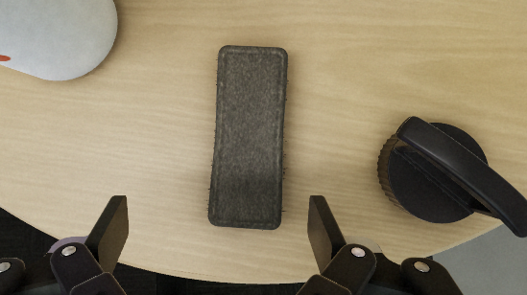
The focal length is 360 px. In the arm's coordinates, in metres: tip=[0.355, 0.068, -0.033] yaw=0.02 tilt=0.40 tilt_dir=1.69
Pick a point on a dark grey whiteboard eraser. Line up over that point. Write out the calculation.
Dark grey whiteboard eraser: pixel (261, 93)
Spot straight below the gripper: (225, 185)
Offset right in the picture ~ 0.025 m
Offset up in the picture ~ 0.064 m
Picture right, in the arm's axes = (cos(yaw), sin(yaw)) = (cos(0.02), sin(0.02)) = (1.000, 0.020)
Picture up, in the arm's axes = (-sin(yaw), cos(yaw)) = (-0.020, 1.000)
Move = offset right * picture right + offset up * picture up = 0.025 * (1.000, 0.020) + 0.064 * (-0.020, 1.000) = (0.024, 0.065) m
Target = tip + move = (0.355, 0.068) + (0.024, 0.065) = (0.379, 0.133) m
Distance to move = sqrt(0.024**2 + 0.065**2) = 0.069 m
Already lined up (within 0.02 m)? 0.069 >= 0.02, so no
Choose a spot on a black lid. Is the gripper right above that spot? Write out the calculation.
Black lid: pixel (451, 181)
Spot straight below the gripper: (225, 185)
Offset right in the picture ~ 0.151 m
Offset up in the picture ~ 0.003 m
Picture right, in the arm's axes = (cos(yaw), sin(yaw)) = (cos(0.02), sin(0.02)) = (1.000, 0.020)
Picture up, in the arm's axes = (-sin(yaw), cos(yaw)) = (-0.020, 1.000)
Move = offset right * picture right + offset up * picture up = 0.151 * (1.000, 0.020) + 0.003 * (-0.020, 1.000) = (0.151, 0.006) m
Target = tip + move = (0.355, 0.068) + (0.151, 0.006) = (0.506, 0.074) m
Distance to move = sqrt(0.151**2 + 0.006**2) = 0.151 m
Lined up (within 0.02 m)? 0.151 >= 0.02, so no
